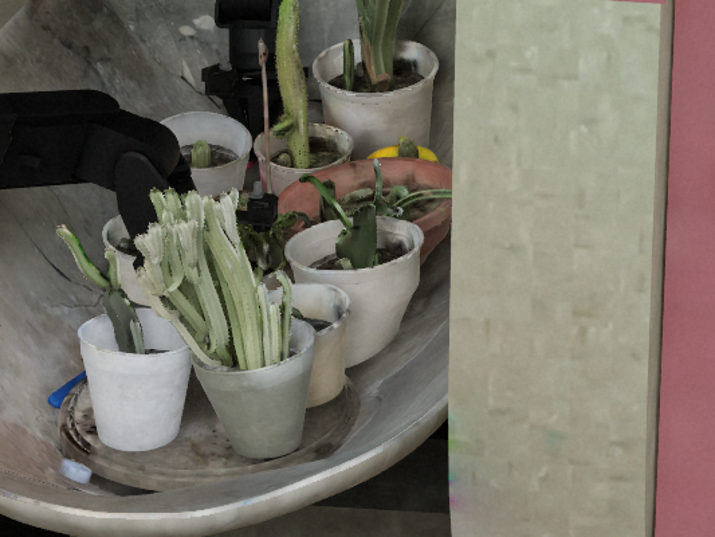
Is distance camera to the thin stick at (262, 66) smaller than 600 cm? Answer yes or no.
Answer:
yes
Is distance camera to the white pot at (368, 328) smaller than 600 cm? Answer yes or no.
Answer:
yes
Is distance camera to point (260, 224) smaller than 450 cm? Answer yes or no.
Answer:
yes
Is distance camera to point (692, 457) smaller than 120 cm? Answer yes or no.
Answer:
no
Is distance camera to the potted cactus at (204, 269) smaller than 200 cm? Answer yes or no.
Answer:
no
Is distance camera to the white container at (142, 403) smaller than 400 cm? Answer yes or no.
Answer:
yes
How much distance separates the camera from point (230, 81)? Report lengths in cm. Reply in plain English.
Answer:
324 cm.
